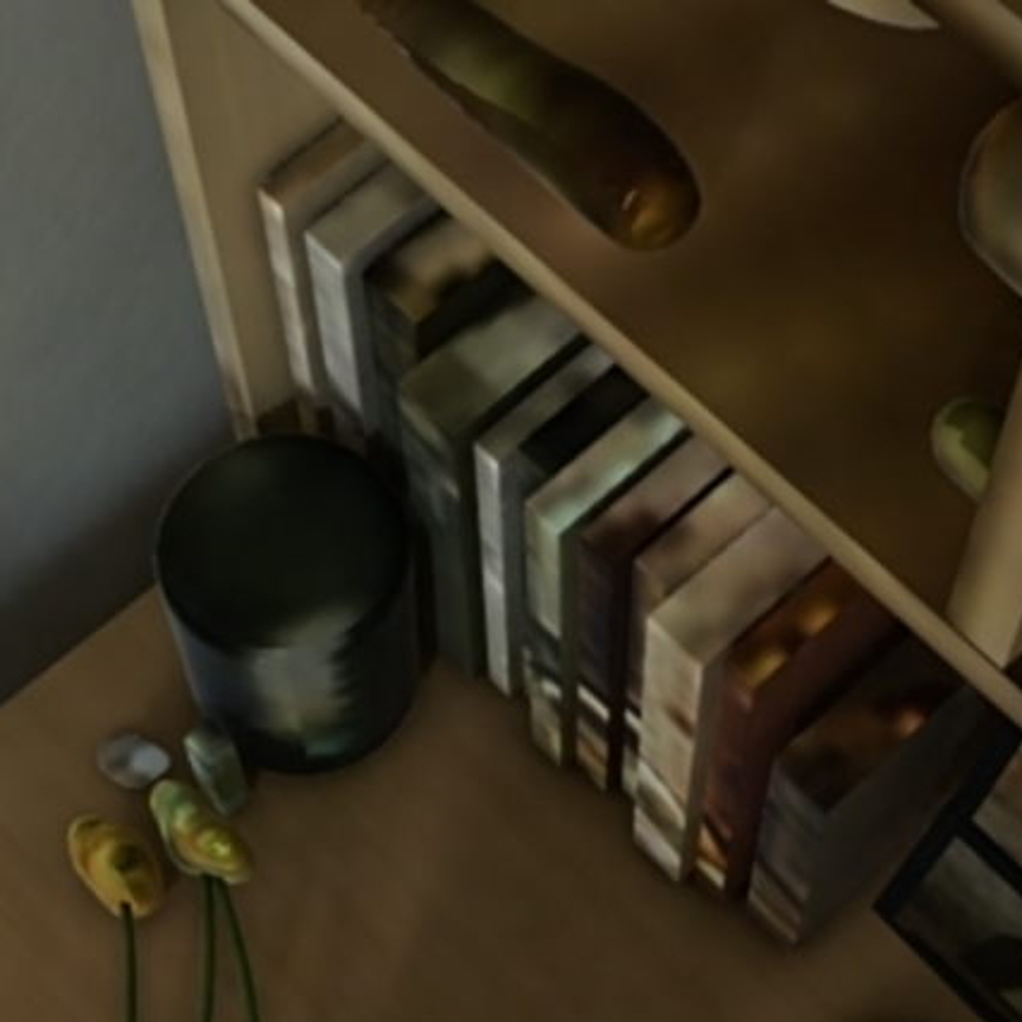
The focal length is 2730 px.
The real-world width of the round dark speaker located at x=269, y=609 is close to 10.8cm.
